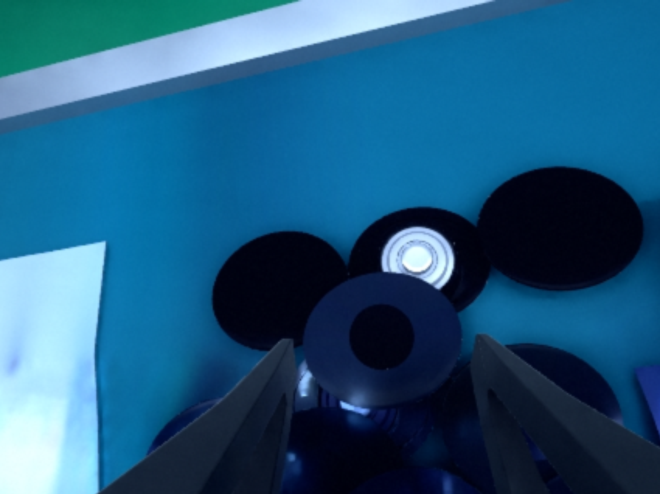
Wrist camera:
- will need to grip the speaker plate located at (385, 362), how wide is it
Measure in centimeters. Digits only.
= 8.1
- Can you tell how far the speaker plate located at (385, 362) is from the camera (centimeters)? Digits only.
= 18.3
